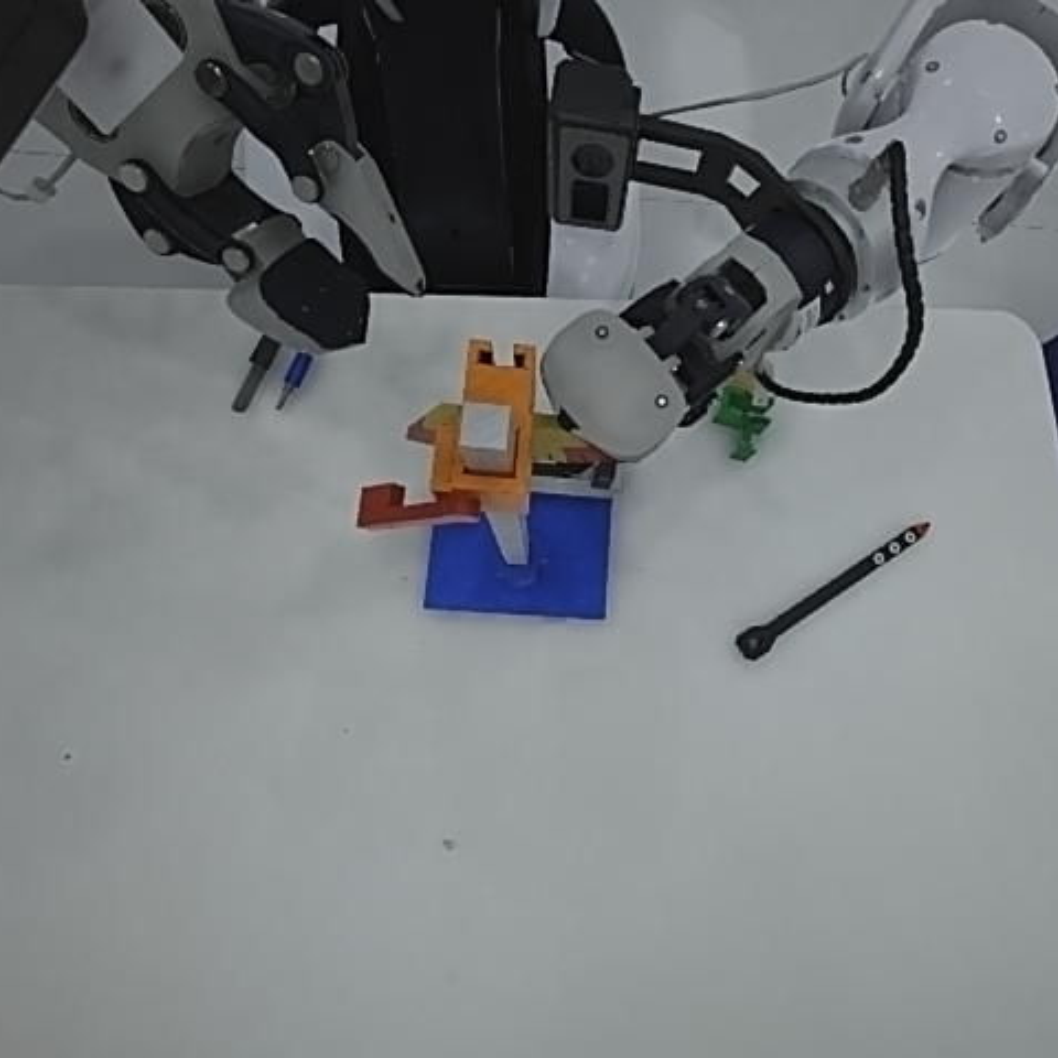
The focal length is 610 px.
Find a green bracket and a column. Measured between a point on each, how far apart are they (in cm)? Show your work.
Green bracket: pixel (746, 452), depth ≈ 47.4 cm
Column: pixel (479, 441), depth ≈ 17.1 cm
Offset in the image plane ≈ 14.3 cm
Depth offset = 47.4 − 17.1 = 30.3 cm
Straight-line distance = √(offset in the image plane² + depth offset²) = √(14.3² + 30.3²) = 33.5 cm
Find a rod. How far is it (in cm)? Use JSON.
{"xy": [893, 549], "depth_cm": 49.4}
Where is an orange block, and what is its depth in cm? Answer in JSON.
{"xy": [516, 393], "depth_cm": 20.1}
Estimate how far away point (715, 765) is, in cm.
44.6
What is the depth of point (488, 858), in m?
0.416
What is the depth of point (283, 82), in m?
0.200
